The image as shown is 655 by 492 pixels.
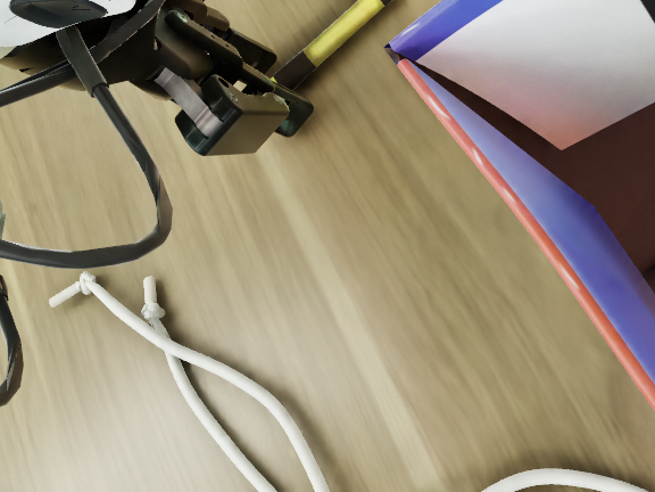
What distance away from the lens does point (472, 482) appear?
1.527 feet

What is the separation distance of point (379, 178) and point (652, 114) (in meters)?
0.198

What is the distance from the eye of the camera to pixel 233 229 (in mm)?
560

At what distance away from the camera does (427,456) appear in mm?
478

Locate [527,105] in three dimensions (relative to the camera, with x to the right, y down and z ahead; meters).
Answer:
(0.056, -0.039, 0.305)

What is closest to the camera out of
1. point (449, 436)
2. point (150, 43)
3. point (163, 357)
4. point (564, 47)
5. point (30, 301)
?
point (564, 47)

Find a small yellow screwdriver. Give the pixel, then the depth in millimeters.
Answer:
[305,60], 555 millimeters

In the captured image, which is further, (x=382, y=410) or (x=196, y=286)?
(x=196, y=286)

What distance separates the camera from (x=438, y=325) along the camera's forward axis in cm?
49.3

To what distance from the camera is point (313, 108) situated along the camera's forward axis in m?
0.549

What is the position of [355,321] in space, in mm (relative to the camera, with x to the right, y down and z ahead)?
(13, 36, 513)

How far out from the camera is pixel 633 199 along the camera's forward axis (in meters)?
0.396

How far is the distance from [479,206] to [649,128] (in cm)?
15.1

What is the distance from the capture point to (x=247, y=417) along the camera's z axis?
525 millimetres

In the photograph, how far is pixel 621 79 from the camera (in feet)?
0.992

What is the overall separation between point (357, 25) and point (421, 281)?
0.458 ft

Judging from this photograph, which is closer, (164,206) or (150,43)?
(164,206)

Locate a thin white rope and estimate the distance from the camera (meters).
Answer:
(160, 337), 0.546 meters

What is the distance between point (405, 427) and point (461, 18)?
0.255 metres
